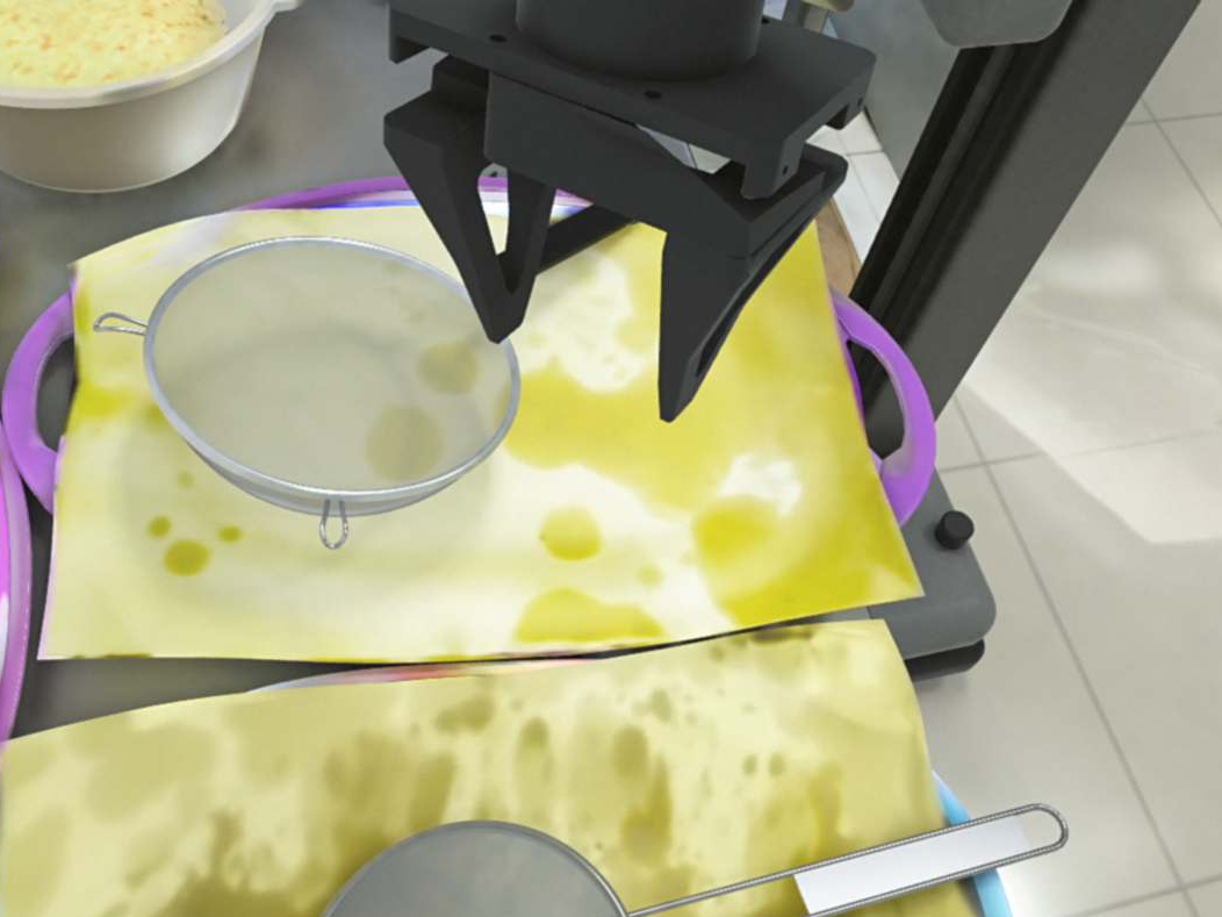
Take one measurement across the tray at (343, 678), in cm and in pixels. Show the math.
Physical span ≈ 16.3 cm
Edges: (281, 682), (595, 661)
Span in pixels = sqrt((595 - 281)^2 + (682 - 661)^2) = 315 px
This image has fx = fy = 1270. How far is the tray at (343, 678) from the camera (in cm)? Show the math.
Distance from the camera = focal length * physical span / span in pixels = 1270 * 16.3 / 315 = 65.7 cm
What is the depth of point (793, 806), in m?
0.647
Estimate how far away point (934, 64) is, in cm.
190.8
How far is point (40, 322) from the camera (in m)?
0.741
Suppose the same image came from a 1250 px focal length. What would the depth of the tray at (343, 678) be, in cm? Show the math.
Distance from the camera = focal length * physical span / span in pixels = 1250 * 16.3 / 315 = 64.7 cm
